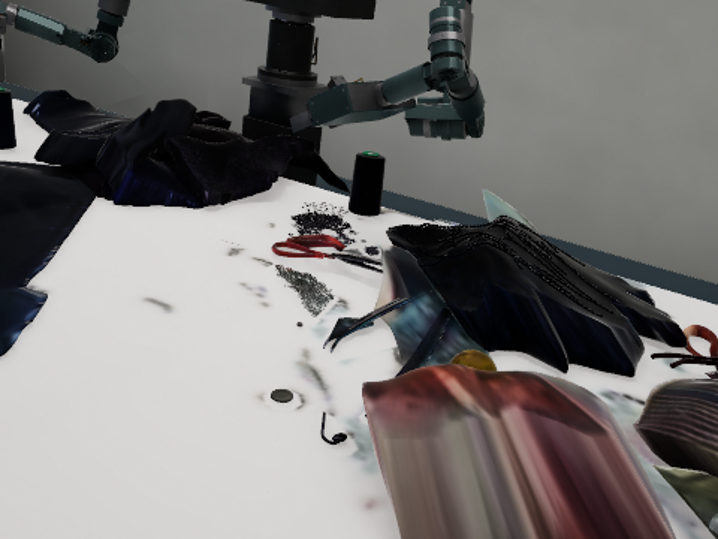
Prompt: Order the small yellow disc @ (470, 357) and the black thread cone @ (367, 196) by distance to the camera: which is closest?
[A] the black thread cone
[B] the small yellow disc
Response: B

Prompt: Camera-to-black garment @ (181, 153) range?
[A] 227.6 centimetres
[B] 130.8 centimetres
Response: B

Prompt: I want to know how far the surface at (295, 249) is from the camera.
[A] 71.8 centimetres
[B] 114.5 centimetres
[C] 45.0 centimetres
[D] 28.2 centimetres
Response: B

